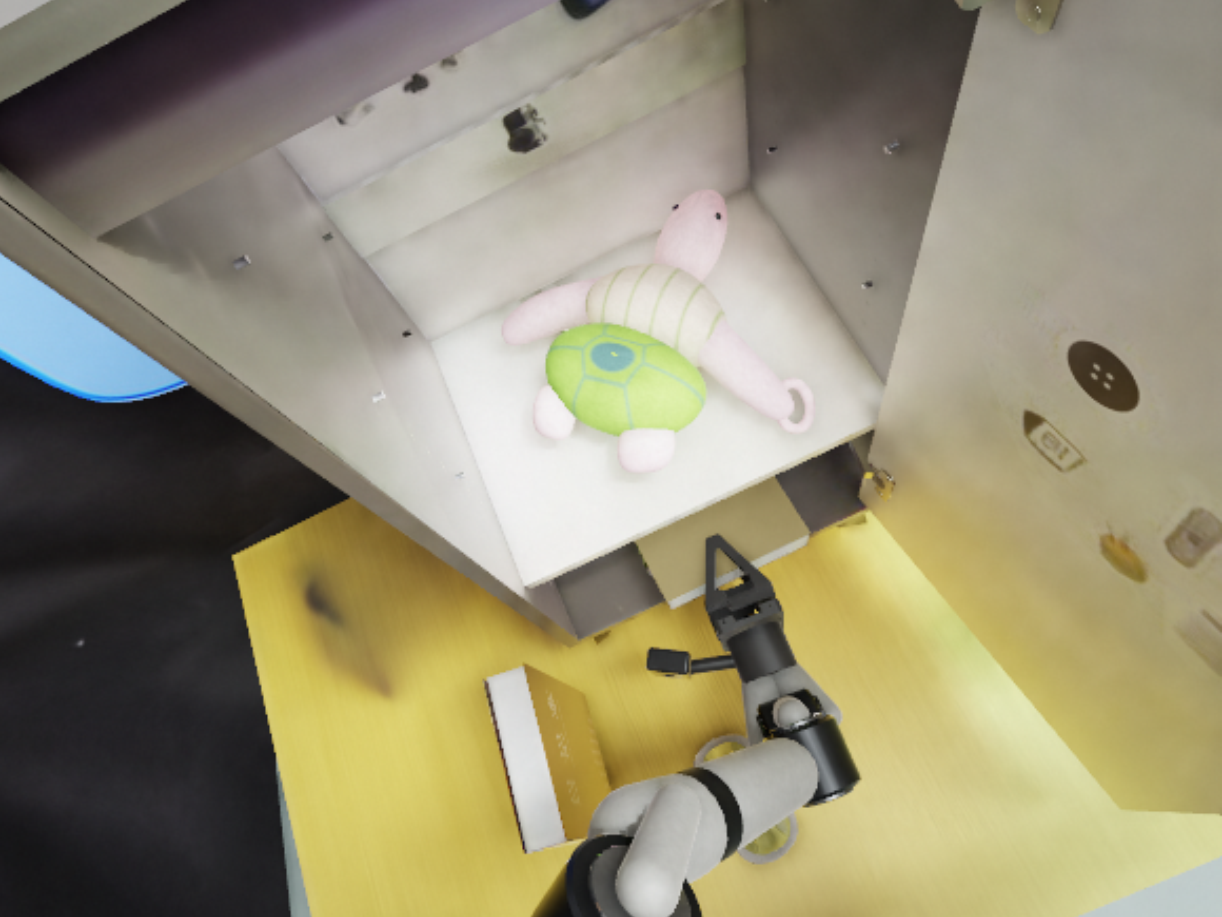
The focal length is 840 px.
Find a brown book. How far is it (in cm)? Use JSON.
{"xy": [550, 709], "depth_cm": 86.0}
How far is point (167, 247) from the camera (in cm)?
34.7
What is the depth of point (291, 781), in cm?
111.2
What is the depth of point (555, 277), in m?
0.884
